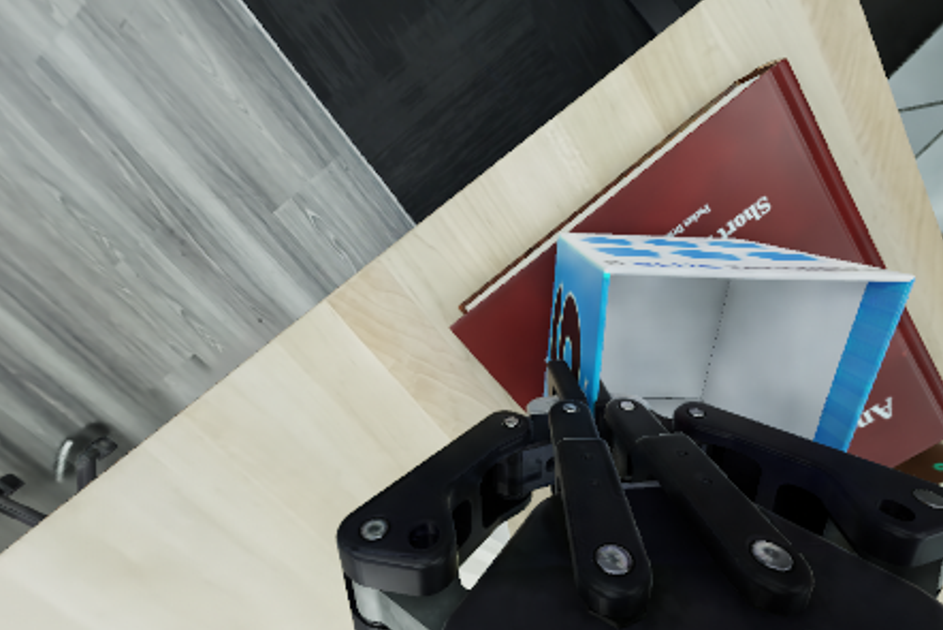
Q1. how far left-right is the dark red book at (726, 171) relative to the hand
A. left by 0.082 metres B. right by 0.082 metres
A1. B. right by 0.082 metres

Q2. Are my fingertips within 0.17 metres of pixel (472, 312)?
A. No B. Yes
A2. B. Yes

Q3. How far left/right must the TCP travel to sit in line with pixel (272, 394)?
A. right by 0.172 metres B. left by 0.172 metres
A3. B. left by 0.172 metres

Q4. From the tips of the fingers, how far forward along the approach axis is the dark red book at (726, 171)?
A. 0.055 metres B. 0.016 metres C. 0.009 metres D. 0.030 metres
A4. A. 0.055 metres

